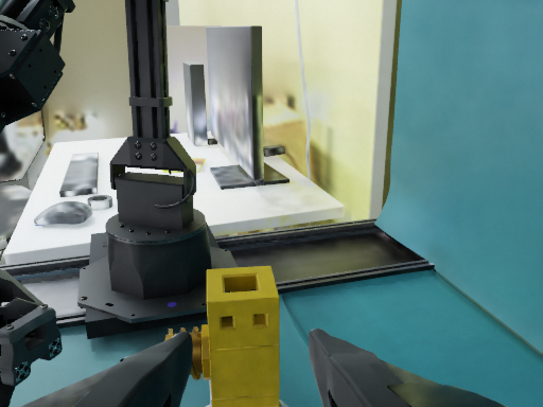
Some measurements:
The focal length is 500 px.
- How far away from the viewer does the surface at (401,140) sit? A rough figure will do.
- Estimated at 32 in.
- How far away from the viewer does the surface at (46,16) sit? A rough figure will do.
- Estimated at 15 in.
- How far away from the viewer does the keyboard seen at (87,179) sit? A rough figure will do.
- Estimated at 49 in.
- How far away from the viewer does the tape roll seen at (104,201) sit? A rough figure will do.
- Estimated at 42 in.
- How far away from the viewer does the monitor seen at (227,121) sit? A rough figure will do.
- Estimated at 52 in.
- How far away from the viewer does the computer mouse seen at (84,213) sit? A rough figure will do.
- Estimated at 39 in.
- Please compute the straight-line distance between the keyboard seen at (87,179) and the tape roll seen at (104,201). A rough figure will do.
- They're about 8 in apart.
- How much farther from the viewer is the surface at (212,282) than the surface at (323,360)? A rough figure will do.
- 2 in.
